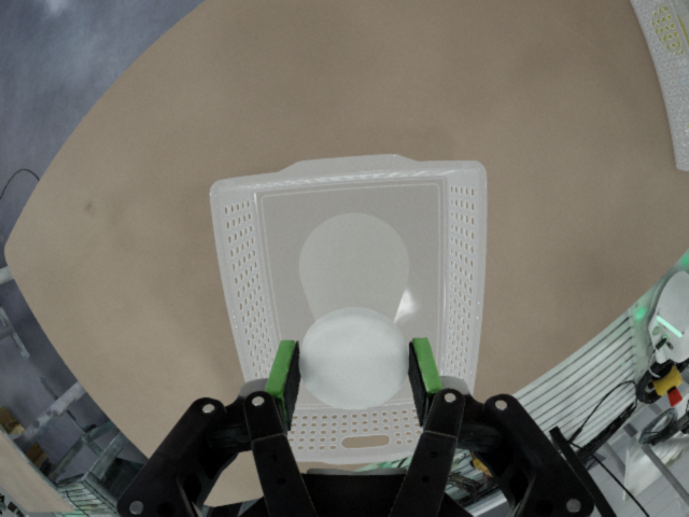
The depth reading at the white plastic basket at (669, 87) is 230 millimeters.
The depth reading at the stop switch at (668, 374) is 457 millimeters.
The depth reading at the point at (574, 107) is 269 millimeters.
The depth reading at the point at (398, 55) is 267 millimeters.
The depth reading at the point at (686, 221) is 292 millimeters.
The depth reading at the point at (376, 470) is 84 millimeters.
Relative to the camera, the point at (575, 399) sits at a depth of 530 millimeters.
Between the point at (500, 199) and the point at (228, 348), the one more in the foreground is the point at (500, 199).
